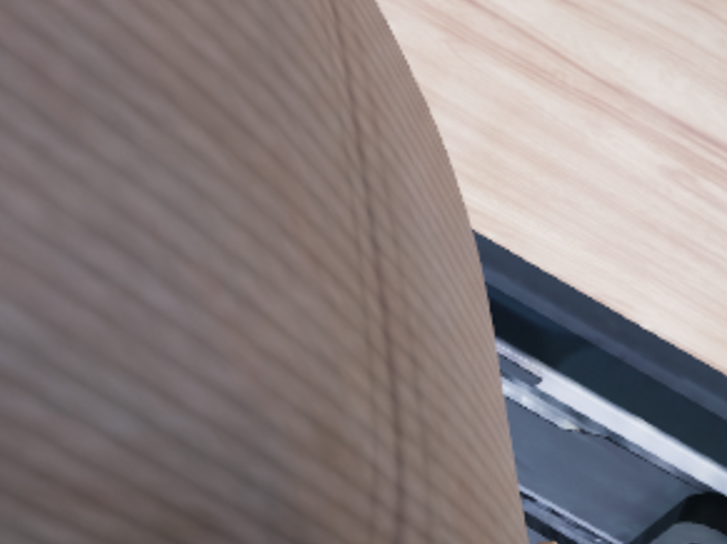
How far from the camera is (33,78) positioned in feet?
0.220

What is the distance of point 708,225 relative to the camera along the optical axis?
30.9cm

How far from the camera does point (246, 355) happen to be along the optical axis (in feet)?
0.240

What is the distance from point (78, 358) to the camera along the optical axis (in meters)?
0.065

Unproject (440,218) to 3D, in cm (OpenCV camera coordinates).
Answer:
(0.6, -0.4, 11.2)

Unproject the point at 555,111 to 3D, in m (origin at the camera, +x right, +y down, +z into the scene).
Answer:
(0.038, -0.032, 0.304)

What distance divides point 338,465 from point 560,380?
0.311m

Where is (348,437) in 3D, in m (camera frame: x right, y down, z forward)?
(-0.001, 0.009, 0.080)

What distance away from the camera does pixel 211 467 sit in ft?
0.231

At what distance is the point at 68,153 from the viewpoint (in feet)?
0.220

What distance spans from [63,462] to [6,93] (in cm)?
1.5

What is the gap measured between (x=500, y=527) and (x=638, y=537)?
0.337m

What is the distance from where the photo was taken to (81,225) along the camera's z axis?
0.067m

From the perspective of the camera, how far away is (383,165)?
0.098 m

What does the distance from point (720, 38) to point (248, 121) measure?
20.3 cm

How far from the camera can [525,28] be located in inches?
11.40
